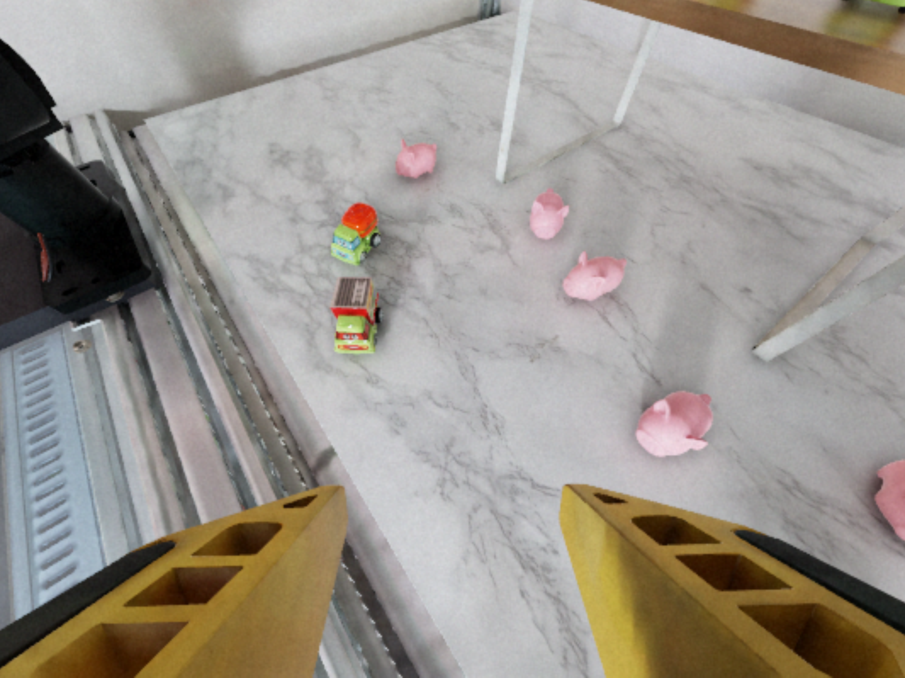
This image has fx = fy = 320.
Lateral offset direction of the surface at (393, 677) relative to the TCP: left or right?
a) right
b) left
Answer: b
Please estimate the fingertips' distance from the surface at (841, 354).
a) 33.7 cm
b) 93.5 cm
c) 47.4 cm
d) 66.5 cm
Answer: a
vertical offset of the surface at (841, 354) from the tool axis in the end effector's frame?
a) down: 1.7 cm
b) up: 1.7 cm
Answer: a
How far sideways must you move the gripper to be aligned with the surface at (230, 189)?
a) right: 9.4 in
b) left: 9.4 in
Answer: b
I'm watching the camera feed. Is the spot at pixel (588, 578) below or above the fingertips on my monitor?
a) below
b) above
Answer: a
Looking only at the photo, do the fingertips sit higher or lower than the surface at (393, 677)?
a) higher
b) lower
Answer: a
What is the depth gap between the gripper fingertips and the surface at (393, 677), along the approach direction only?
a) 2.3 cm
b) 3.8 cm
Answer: b
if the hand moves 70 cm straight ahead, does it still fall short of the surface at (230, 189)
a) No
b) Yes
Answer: a
